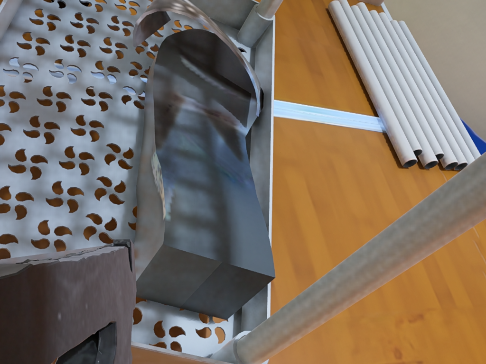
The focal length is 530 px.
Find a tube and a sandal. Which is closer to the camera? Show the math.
Tube: at (414, 243), depth ~ 17.3 cm
Sandal: at (211, 246), depth ~ 26.2 cm
Comparison: 17.3 < 26.2
Closer: tube
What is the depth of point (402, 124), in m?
0.576
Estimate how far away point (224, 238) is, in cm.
27.0
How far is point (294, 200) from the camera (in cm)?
45.6
